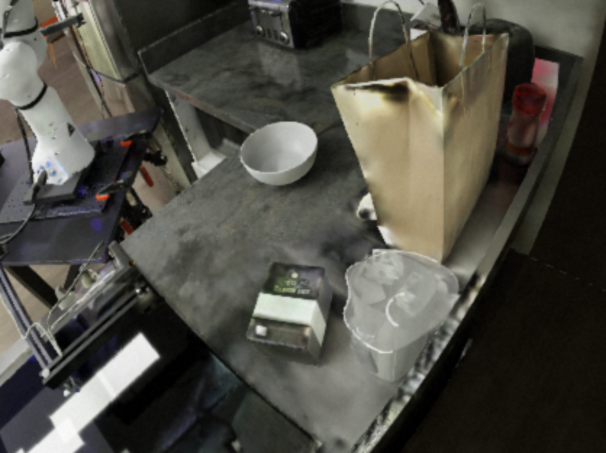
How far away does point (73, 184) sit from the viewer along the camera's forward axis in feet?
2.96

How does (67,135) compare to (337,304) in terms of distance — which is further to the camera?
(67,135)

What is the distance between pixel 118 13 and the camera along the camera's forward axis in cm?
115.6

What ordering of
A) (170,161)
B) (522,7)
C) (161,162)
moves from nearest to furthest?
(522,7) → (161,162) → (170,161)

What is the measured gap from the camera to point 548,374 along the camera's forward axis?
1.19 metres

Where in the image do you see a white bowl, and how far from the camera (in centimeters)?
(274, 148), 89.6 centimeters

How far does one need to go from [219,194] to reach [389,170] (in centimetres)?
43.1

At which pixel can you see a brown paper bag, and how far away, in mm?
(412, 174), 540 mm

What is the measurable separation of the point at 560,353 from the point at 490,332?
30.1 cm

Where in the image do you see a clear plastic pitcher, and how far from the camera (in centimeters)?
(402, 306), 41.8 centimeters

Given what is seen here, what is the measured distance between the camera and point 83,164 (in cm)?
93.7

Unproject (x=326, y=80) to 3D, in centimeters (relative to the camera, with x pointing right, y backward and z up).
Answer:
(6.6, -107.9, 42.8)

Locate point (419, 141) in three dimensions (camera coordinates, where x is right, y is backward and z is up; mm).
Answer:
(159, -502, 115)

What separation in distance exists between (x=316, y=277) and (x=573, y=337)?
4.200 ft

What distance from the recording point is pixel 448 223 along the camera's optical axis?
0.57 meters

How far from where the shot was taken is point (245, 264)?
0.72 metres

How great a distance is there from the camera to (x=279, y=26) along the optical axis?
3.957ft

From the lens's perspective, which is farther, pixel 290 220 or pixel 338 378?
pixel 290 220

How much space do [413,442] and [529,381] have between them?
475 millimetres

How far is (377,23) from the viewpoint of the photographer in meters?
1.21

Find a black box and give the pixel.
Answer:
(296, 327)
